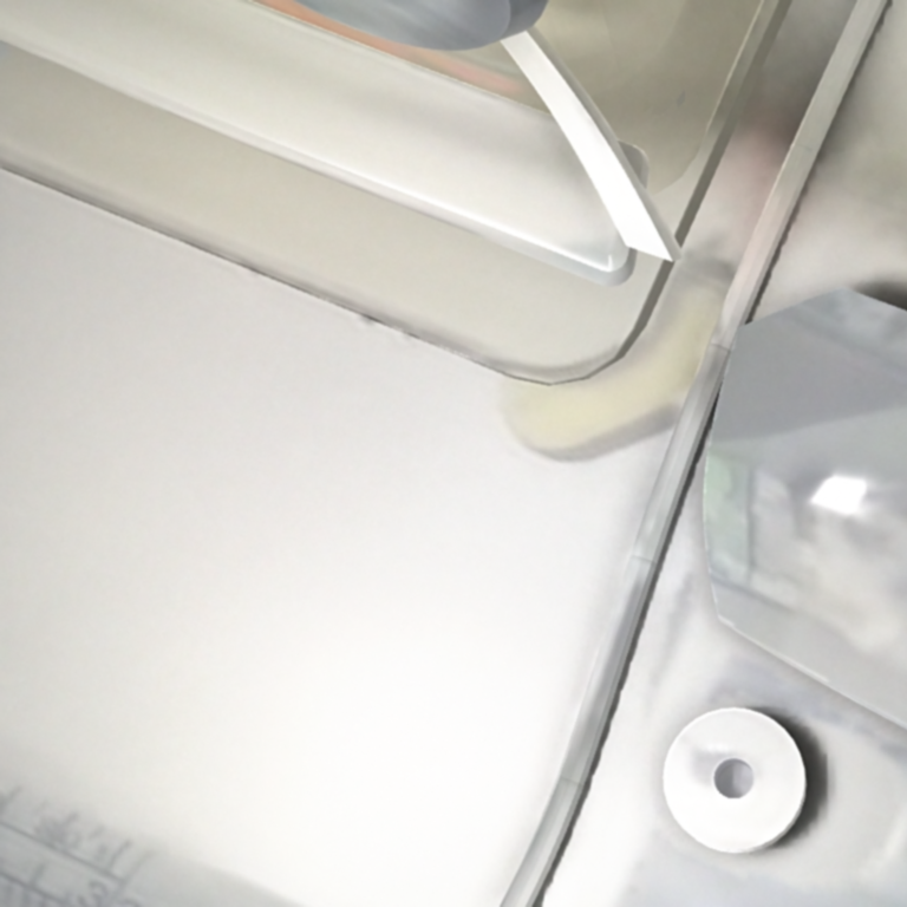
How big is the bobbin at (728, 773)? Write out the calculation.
True size ≈ 2.1 cm
Opposite edges: (683, 728), (786, 831)
Size in the image = √((786 - 683)² + (831 - 728)²) = 146 px
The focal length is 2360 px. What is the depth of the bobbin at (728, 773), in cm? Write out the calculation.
Depth = focal length × true size / size in the image = 2360 × 2.1 / 146 = 33.9 cm
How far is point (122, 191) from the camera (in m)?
0.392
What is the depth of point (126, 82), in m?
0.320
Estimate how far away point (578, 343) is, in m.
0.378
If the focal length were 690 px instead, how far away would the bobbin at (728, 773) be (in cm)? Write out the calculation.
Depth = focal length × true size / size in the image = 690 × 2.1 / 146 = 9.9 cm
